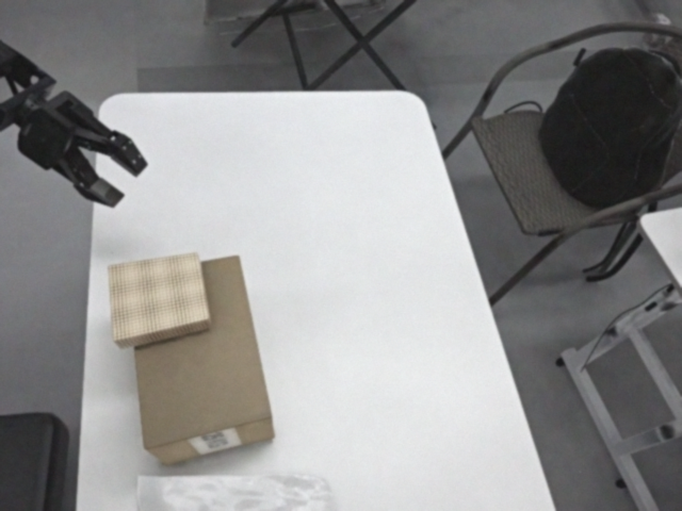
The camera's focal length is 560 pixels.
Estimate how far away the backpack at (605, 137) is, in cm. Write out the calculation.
True span ~ 40.0 cm
Opposite edges: (586, 205), (633, 45)
Span in pixels = sqrt((633 - 586)**2 + (205 - 45)**2) = 167 px
Depth = focal length * true span / span in pixels = 560 * 40.0 / 167 = 134.1 cm
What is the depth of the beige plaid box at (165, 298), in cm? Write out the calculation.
True span ~ 10.8 cm
Opposite edges: (110, 308), (205, 292)
Span in pixels = sqrt((205 - 110)**2 + (308 - 292)**2) = 96 px
Depth = focal length * true span / span in pixels = 560 * 10.8 / 96 = 63.0 cm
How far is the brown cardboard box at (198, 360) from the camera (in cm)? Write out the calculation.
True span ~ 14.1 cm
Opposite edges: (136, 373), (258, 348)
Span in pixels = sqrt((258 - 136)**2 + (373 - 348)**2) = 125 px
Depth = focal length * true span / span in pixels = 560 * 14.1 / 125 = 63.2 cm
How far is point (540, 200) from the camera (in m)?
1.496
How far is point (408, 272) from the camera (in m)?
0.891
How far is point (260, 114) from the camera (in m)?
1.012
